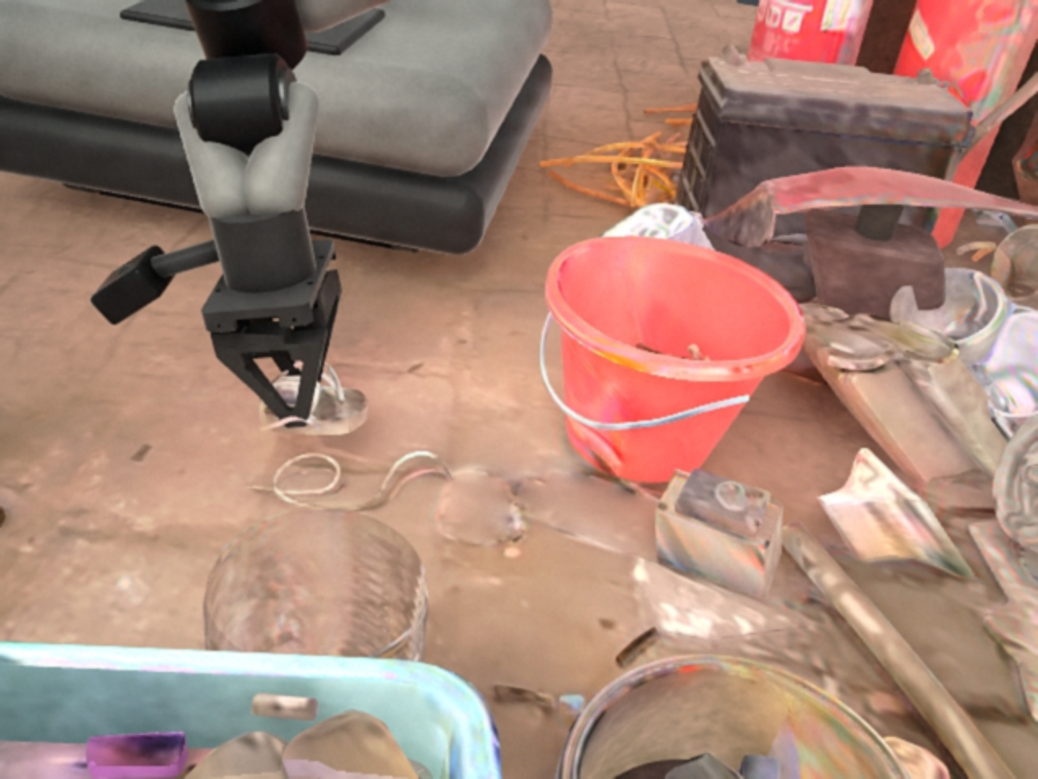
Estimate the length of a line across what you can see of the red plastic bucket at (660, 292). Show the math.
Real span ≈ 16.8 cm
Edge pixels: (554, 260), (734, 416)
Apparent span = √((734 − 554)² + (416 − 260)²) = 238 px
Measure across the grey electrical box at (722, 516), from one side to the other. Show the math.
Real span ≈ 6.8 cm
Edge pixels: (703, 577), (735, 480)
Apparent span = √((735 − 703)² + (577 − 480)²) = 102 px
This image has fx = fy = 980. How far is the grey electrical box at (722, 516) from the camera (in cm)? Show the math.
Distance from the camera = focal length × real span ÷ apparent span = 980 × 6.8 ÷ 102 = 65.3 cm
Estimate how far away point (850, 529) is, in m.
0.67
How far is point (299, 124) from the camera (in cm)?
58.1
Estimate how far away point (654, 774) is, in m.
0.49
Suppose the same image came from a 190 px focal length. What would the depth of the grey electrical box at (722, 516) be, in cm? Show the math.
Distance from the camera = focal length × real span ÷ apparent span = 190 × 6.8 ÷ 102 = 12.7 cm
